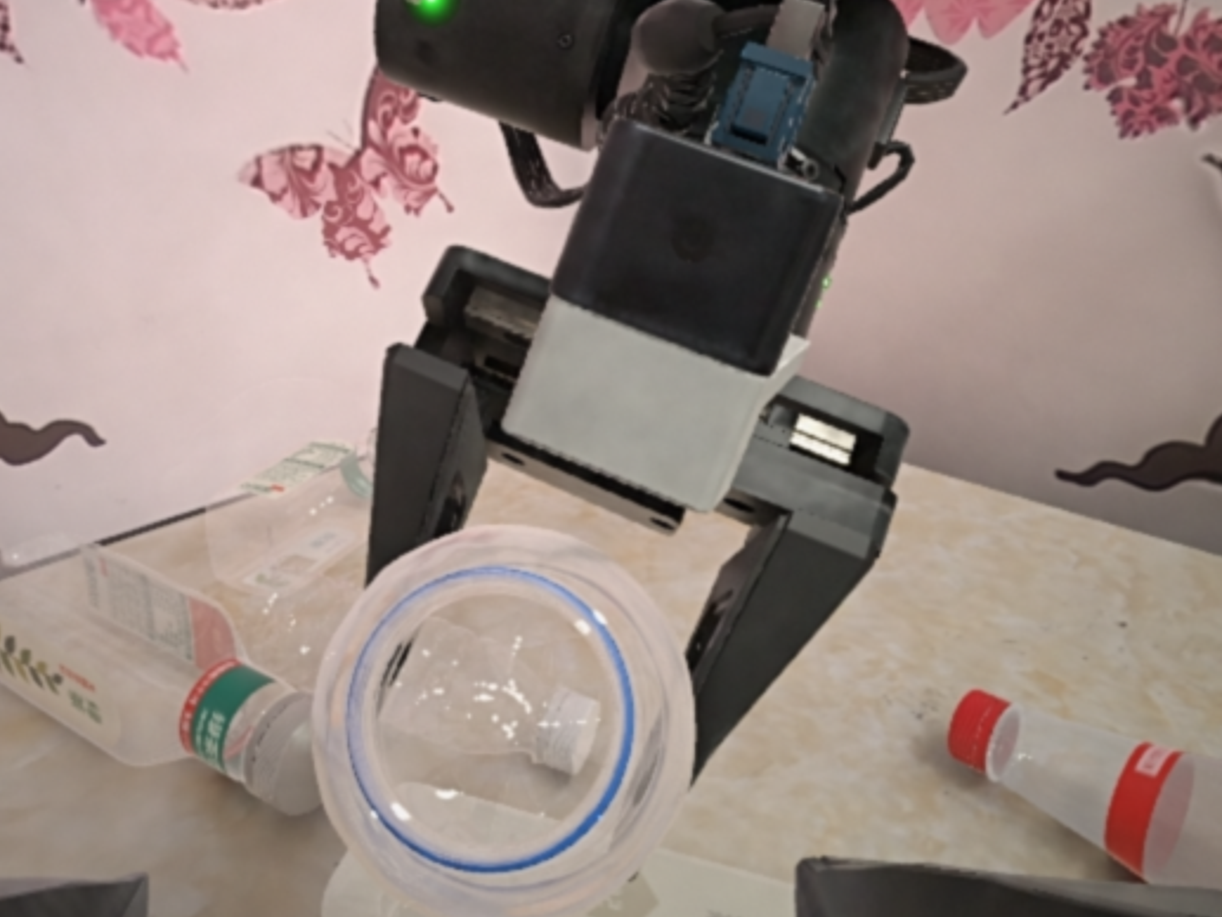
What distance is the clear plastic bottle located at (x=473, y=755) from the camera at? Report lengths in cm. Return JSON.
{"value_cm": 23.8}
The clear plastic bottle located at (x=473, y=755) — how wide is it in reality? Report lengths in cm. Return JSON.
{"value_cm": 5.0}
